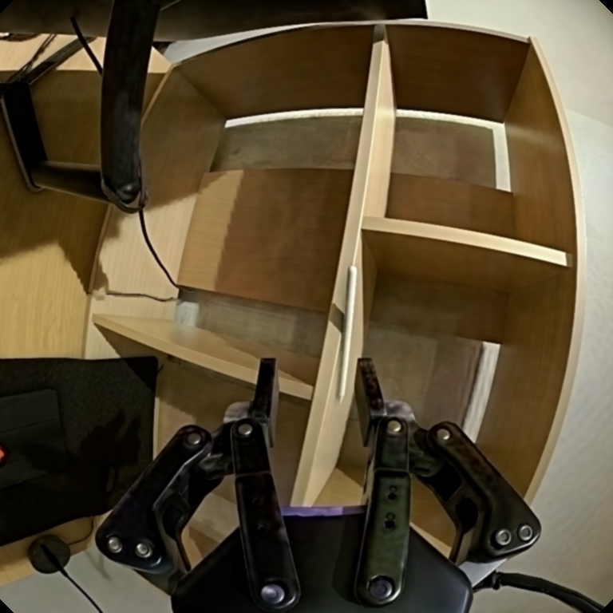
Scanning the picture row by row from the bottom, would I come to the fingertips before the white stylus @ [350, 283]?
Yes
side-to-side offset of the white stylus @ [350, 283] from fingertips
Right: 3.8 cm
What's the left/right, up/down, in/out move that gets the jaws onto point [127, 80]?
Left: 15.5 cm, then up: 18.2 cm, then forward: 12.7 cm
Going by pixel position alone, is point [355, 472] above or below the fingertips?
Below
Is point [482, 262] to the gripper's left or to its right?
Right
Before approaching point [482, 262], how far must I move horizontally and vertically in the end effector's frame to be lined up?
Right: 21.9 cm, then down: 1.6 cm
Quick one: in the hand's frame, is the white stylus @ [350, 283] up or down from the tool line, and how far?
Down: 2.3 cm
